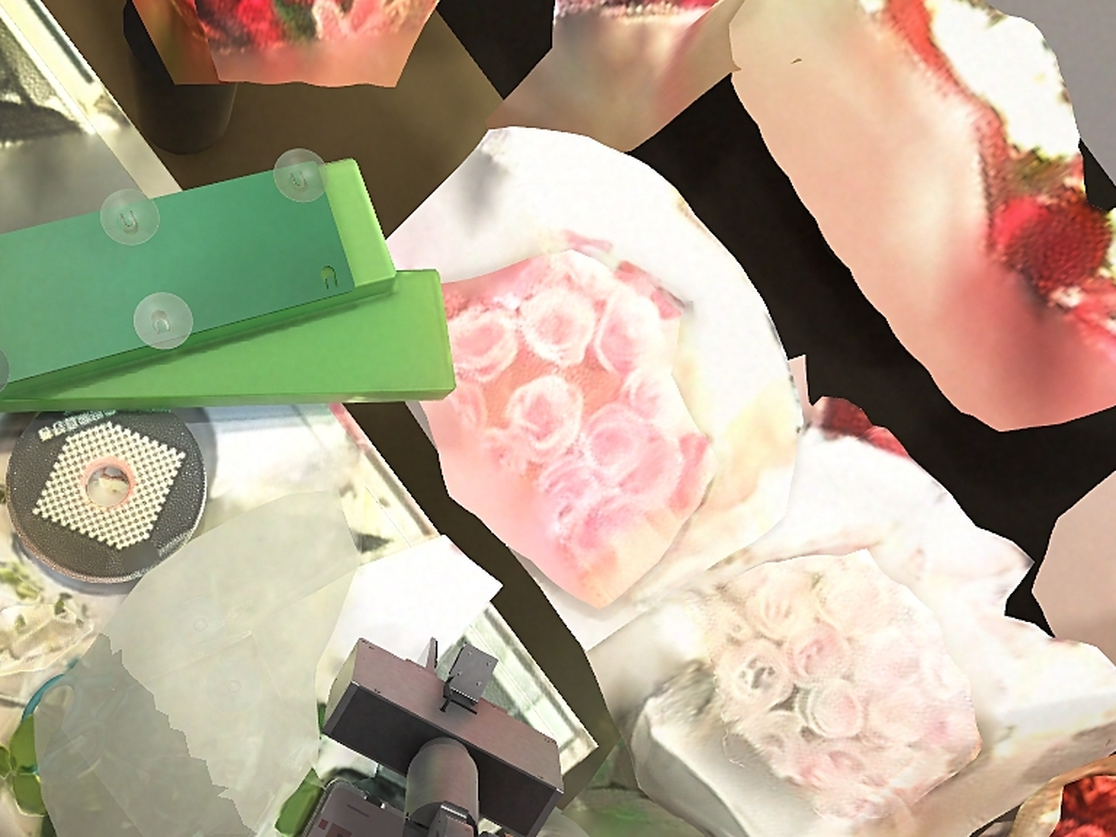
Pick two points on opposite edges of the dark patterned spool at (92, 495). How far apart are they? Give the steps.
Physical size ≈ 15.2 cm
Edge pixels: (6, 499), (206, 492)
Size in the image = √((206 - 6)² + (499 - 492)²) = 200 px
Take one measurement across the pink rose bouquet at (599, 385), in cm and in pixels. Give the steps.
Physical size ≈ 44.1 cm
Edge pixels: (434, 190), (738, 549)
Size in the image = √((738 - 434)² + (549 - 190)²) = 470 px
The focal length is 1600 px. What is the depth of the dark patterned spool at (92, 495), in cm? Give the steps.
Distance = focal length · physical size / size in the image = 1600 · 15.2 / 200 = 121.6 cm
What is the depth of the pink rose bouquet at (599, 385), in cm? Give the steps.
Distance = focal length · physical size / size in the image = 1600 · 44.1 / 470 = 150.1 cm
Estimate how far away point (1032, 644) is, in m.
1.553
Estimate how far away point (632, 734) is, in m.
1.486
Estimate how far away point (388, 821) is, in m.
1.272
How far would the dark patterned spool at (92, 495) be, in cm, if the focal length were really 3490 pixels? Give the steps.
Distance = focal length · physical size / size in the image = 3490 · 15.2 / 200 = 265.2 cm
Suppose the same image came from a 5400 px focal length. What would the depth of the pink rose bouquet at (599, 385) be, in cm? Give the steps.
Distance = focal length · physical size / size in the image = 5400 · 44.1 / 470 = 506.7 cm
